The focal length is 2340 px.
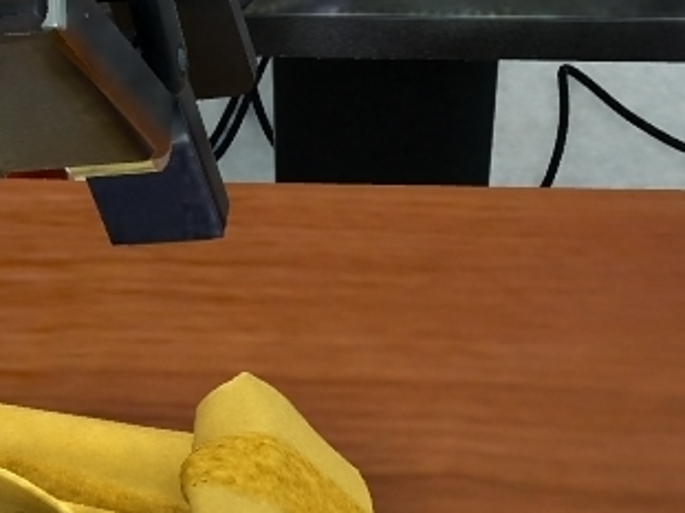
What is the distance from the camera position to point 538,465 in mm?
528

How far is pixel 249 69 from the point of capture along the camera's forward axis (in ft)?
1.425

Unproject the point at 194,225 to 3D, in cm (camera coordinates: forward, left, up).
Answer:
(40.9, 2.6, 0.5)

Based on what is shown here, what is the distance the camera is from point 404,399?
0.540 m

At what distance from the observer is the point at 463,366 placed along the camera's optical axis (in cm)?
54.7

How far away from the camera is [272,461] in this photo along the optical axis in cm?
46.6

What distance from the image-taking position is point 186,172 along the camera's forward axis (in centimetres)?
40.0

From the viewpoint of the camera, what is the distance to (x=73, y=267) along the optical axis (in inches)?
22.31

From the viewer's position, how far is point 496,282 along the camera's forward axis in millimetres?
565

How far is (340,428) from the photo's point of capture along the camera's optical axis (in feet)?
1.752

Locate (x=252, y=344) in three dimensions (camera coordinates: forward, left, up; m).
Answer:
(0.551, 0.021, -0.021)

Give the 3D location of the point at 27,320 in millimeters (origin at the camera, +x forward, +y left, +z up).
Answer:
(555, 75, -15)
